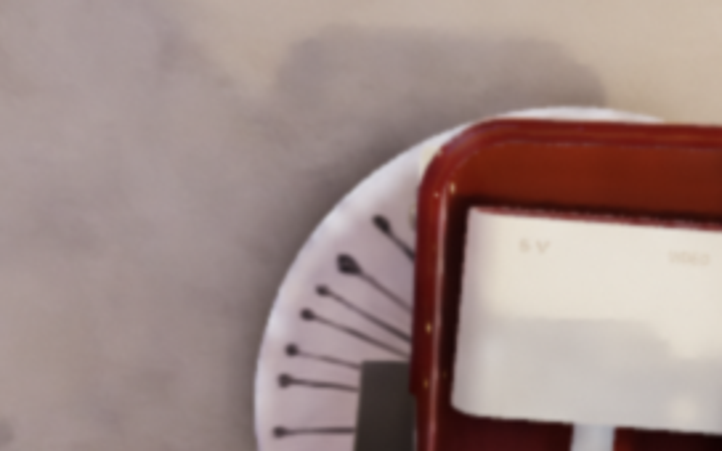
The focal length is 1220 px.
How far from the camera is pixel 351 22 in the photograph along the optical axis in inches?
7.67

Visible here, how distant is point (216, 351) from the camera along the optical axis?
0.691 ft

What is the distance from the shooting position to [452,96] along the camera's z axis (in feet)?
0.65

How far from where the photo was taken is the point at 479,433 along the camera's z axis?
17.0cm

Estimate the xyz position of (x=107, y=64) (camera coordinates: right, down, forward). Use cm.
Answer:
(-4.1, -2.6, 19.9)

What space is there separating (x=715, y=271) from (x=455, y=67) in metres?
0.06

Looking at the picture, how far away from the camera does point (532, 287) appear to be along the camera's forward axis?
0.501 feet

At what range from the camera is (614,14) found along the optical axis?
19.2 centimetres

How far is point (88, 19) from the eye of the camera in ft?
0.65

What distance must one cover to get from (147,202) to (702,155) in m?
0.09

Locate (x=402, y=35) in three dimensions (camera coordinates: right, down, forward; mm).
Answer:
(7, -30, 195)

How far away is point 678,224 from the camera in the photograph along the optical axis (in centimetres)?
15.6
